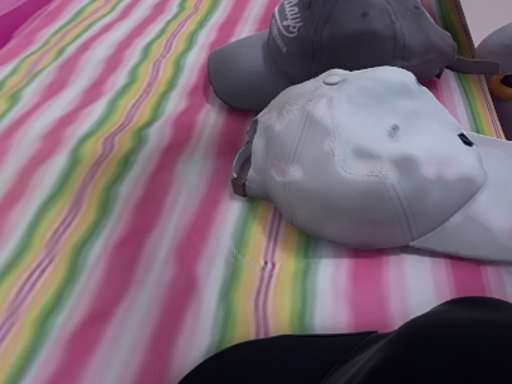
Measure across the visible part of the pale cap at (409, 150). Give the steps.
Real size ≈ 13.0 cm
Endpoints: (400, 245), (416, 78)
Size in pixels = sqrt((416 - 400)^2 + (245 - 78)^2) = 168 px
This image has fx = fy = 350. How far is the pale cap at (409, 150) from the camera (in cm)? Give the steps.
Distance from the camera = focal length * real size / size in pixels = 350 * 13.0 / 168 = 27.1 cm
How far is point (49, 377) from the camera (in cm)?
24.8
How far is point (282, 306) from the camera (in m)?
0.262
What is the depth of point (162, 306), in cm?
27.5
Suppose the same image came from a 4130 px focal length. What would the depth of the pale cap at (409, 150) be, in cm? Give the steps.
Distance from the camera = focal length * real size / size in pixels = 4130 * 13.0 / 168 = 319.6 cm
